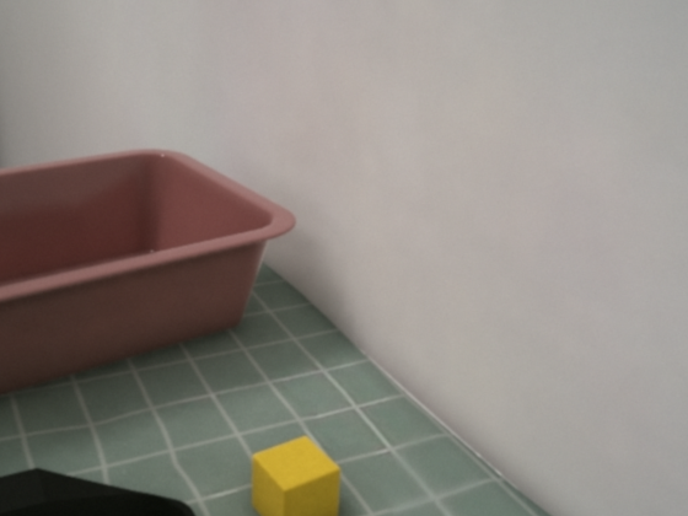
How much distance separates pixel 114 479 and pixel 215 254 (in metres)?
0.166

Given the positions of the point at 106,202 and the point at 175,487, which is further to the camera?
the point at 106,202

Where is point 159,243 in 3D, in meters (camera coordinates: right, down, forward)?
(-0.159, -0.012, 0.723)

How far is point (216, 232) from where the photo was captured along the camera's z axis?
25.74 inches

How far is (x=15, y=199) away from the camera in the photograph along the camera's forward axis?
660mm

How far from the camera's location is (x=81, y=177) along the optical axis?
0.690m

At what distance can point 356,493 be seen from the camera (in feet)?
1.488

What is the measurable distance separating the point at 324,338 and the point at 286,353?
3.5cm

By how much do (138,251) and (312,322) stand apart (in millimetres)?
189

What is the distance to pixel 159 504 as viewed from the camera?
41.6 cm

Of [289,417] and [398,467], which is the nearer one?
[398,467]

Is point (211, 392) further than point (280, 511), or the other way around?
point (211, 392)

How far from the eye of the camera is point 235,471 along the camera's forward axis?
466 millimetres

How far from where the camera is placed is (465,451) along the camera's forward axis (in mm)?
493

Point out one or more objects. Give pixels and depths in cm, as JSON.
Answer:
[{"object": "yellow cube", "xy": [294, 495], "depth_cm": 40.7}, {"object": "pink container", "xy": [154, 261], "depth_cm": 51.5}]

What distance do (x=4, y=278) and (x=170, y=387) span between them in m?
0.209

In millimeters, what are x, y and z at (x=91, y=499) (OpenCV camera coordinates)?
(-121, 116, 404)

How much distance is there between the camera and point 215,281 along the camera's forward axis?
57.5 centimetres
